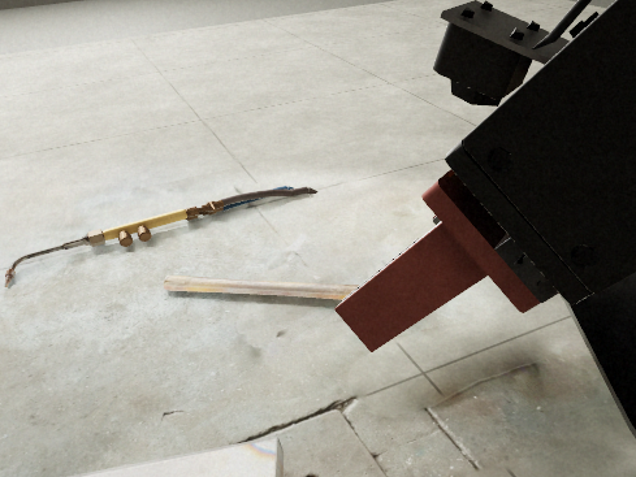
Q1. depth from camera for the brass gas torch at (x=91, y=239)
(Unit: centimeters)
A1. 117.5 cm.

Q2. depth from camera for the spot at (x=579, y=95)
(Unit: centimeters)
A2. 11.9 cm.

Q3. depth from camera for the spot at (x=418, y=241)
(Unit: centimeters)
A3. 18.4 cm.

